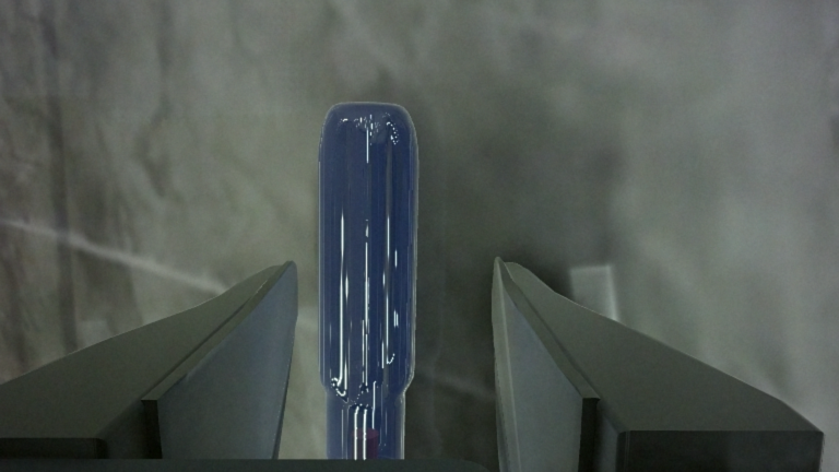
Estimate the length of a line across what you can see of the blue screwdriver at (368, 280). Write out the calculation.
True size ≈ 1.9 cm
Endpoints: (318, 280), (416, 280)
Size in pixels = 416 - 318 = 98 px
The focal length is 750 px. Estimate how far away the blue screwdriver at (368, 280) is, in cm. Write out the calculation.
Distance = focal length * true size / size in pixels = 750 * 1.9 / 98 = 14.5 cm
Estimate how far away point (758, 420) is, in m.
0.076
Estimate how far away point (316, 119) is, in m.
0.161
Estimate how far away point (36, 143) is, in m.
0.188
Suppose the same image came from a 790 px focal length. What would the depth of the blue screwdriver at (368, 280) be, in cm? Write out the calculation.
Distance = focal length * true size / size in pixels = 790 * 1.9 / 98 = 15.3 cm
